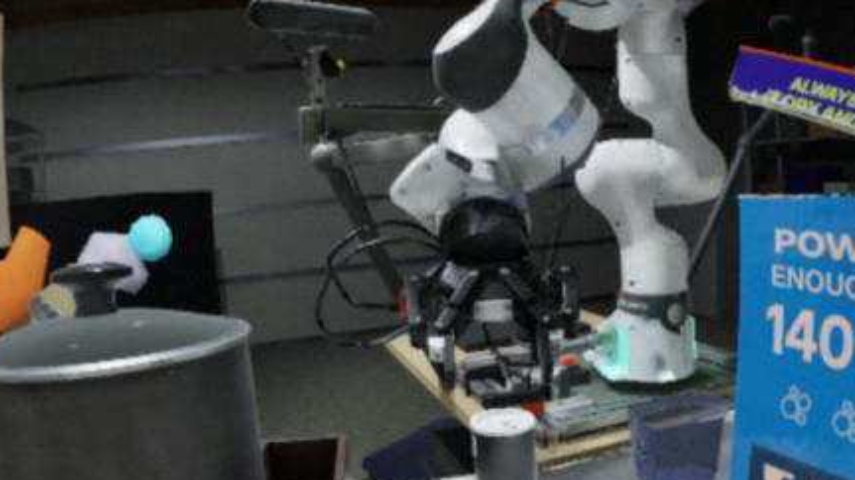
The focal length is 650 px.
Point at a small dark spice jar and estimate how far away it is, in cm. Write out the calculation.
Pixel: (500, 477)
Endpoints: (476, 477), (537, 474)
Size in pixels = sqrt((537 - 476)**2 + (477 - 474)**2) = 61 px
Real size ~ 4.1 cm
Depth = focal length * real size / size in pixels = 650 * 4.1 / 61 = 43.7 cm
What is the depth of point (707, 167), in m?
0.946
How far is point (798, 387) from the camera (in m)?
0.293
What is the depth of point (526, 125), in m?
0.572
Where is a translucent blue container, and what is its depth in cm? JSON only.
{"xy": [687, 429], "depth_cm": 46.9}
